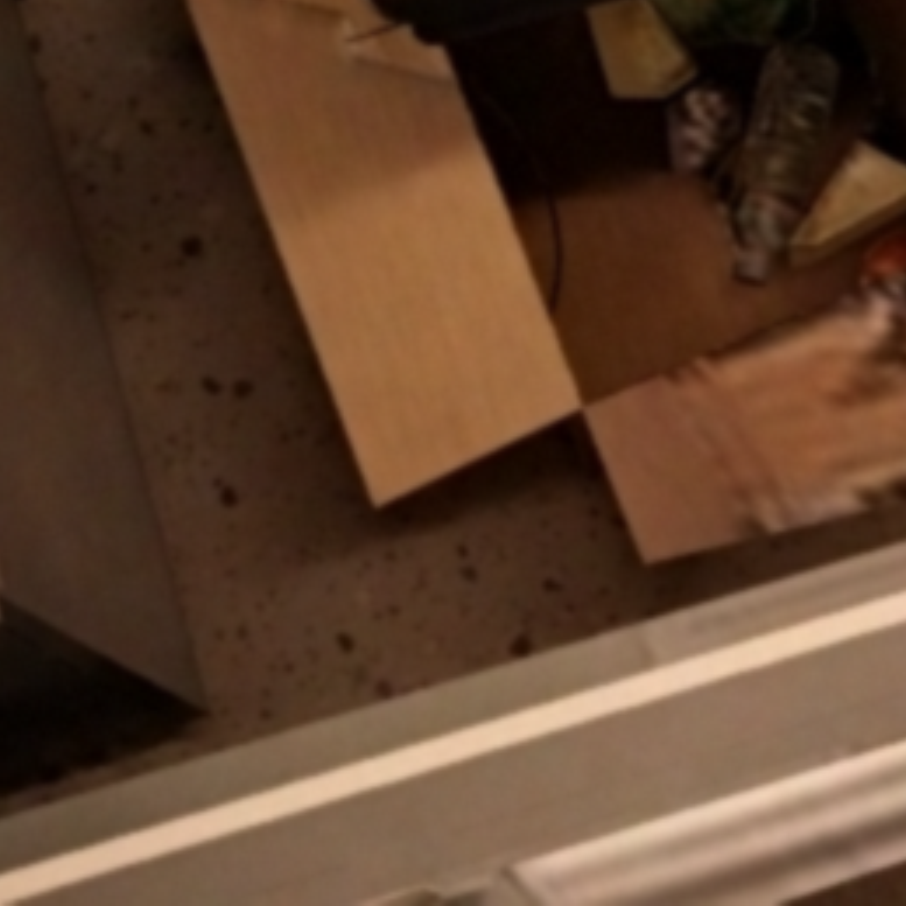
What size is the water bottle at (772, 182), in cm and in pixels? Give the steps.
Actual span ≈ 19.7 cm
Edges: (748, 282), (807, 46)
Span in the image = √((807 − 748)² + (282 − 46)²) = 243 px
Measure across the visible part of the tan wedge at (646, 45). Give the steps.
Actual span ≈ 6.2 cm
Edges: (601, 59), (674, 37)
Span in the image = √((674 − 601)² + (59 − 37)²) = 76 px
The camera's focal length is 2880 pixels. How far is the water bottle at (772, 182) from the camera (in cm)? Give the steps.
Distance = focal length × actual span / span in the image = 2880 × 19.7 / 243 = 233.5 cm
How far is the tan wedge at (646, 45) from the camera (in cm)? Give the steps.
Distance = focal length × actual span / span in the image = 2880 × 6.2 / 76 = 234.9 cm
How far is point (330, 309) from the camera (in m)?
2.063
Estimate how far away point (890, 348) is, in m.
2.004
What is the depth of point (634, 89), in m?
2.328
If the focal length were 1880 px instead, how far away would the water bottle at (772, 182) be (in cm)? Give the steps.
Distance = focal length × actual span / span in the image = 1880 × 19.7 / 243 = 152.4 cm
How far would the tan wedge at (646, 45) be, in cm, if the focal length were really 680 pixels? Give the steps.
Distance = focal length × actual span / span in the image = 680 × 6.2 / 76 = 55.5 cm
